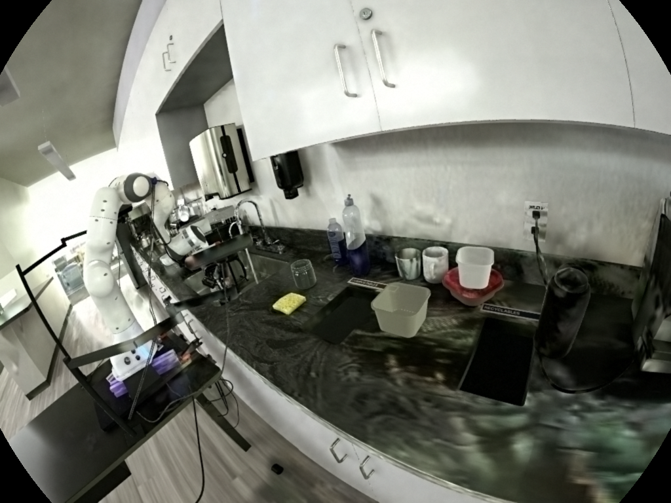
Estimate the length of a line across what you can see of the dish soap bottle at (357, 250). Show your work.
True span ≈ 24.1 cm
Edges: (350, 206), (361, 275)
Span in pixels = √((361 - 350)² + (275 - 206)²) = 70 px
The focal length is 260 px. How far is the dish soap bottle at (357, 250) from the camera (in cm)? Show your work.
Depth = focal length × true span / span in pixels = 260 × 24.1 / 70 = 89.5 cm
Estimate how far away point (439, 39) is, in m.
0.280
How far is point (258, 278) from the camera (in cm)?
139.7
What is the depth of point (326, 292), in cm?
85.3
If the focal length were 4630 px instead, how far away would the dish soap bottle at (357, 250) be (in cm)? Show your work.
Depth = focal length × true span / span in pixels = 4630 × 24.1 / 70 = 1594.0 cm
